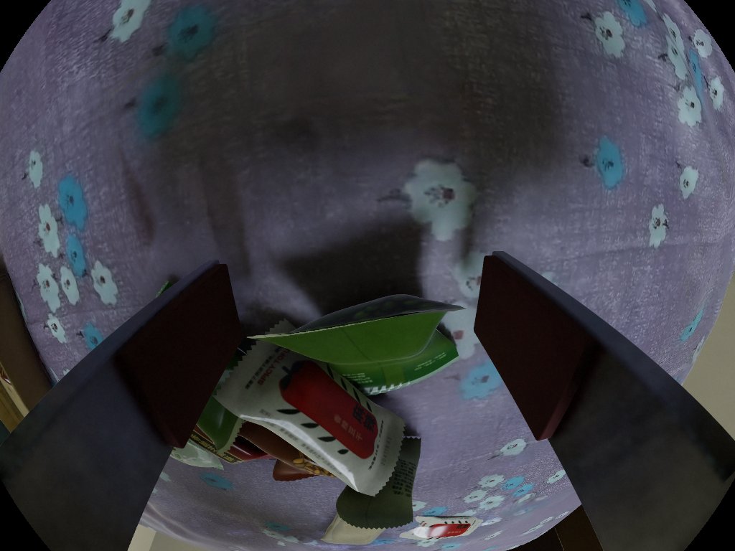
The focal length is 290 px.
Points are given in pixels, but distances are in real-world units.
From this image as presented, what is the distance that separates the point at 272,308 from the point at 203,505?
240 mm

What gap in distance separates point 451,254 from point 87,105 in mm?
160

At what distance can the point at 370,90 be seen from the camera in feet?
0.243

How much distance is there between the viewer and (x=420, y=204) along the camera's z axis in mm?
88

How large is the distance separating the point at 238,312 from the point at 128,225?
2.29 inches

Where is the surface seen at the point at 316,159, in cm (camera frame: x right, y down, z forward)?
(-1.5, -3.5, 8.2)

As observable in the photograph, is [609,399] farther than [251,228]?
No

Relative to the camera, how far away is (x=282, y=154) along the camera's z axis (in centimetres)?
8.0

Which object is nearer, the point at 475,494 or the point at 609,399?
the point at 609,399

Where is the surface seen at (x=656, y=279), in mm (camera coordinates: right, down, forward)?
(152, 2, 98)

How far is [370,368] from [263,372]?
1.39 inches

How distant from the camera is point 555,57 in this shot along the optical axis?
0.218ft

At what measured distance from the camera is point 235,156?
0.080 metres

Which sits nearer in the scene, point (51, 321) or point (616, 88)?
point (616, 88)

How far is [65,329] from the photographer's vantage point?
10.1cm

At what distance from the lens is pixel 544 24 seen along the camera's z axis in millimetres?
62

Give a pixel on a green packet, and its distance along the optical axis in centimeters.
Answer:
(382, 354), 7.7 centimeters

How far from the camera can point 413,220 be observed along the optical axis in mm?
90
